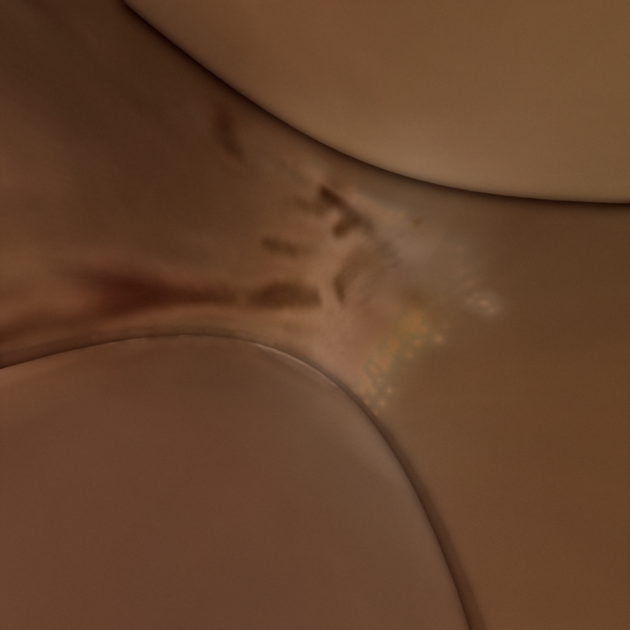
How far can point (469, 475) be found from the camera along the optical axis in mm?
38

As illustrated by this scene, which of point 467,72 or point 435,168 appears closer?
point 467,72

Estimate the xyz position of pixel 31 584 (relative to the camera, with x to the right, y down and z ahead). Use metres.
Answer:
(-0.031, 0.029, 0.020)

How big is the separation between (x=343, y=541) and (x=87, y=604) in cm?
3.3

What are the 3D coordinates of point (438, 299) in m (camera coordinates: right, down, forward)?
(0.033, -0.004, 0.051)

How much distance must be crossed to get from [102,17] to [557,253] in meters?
0.094

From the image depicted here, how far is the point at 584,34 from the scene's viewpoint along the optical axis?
16 millimetres

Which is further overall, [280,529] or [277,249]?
[277,249]

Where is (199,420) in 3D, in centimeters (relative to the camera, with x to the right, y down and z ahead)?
(-2.5, 2.3, 4.0)

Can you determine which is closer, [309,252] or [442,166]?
[442,166]

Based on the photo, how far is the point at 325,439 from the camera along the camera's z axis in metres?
0.047

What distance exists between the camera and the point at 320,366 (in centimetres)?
7.0

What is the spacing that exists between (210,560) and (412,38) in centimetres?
7.0

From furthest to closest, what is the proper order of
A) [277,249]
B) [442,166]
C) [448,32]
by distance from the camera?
[277,249], [442,166], [448,32]

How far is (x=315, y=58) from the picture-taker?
2.9 centimetres

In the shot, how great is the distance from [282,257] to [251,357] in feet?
0.115

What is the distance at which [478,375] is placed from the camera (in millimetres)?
42

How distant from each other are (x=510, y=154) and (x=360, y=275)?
0.038 metres

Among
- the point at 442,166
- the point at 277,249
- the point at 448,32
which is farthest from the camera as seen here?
the point at 277,249

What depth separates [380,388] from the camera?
58 mm

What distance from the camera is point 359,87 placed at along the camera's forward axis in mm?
31

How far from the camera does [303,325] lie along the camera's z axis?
7.0 centimetres

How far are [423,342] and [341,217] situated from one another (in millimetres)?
45
